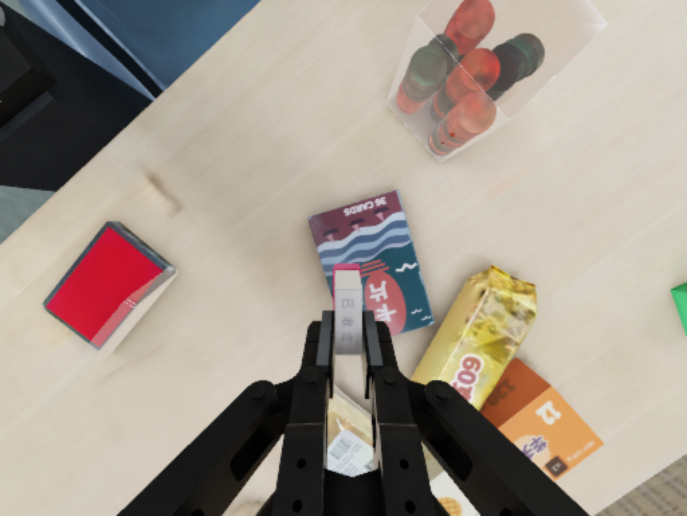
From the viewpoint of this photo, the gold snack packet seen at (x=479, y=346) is 255 mm away.
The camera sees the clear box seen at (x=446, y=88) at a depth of 183 mm.
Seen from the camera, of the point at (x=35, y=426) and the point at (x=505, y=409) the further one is the point at (x=35, y=426).
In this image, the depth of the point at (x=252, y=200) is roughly 281 mm.
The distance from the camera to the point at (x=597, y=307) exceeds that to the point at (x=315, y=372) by 195 mm.
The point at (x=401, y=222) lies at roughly 267 mm from the camera.
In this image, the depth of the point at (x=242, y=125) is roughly 271 mm.
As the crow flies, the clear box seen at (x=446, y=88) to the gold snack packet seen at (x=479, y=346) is 223 mm.
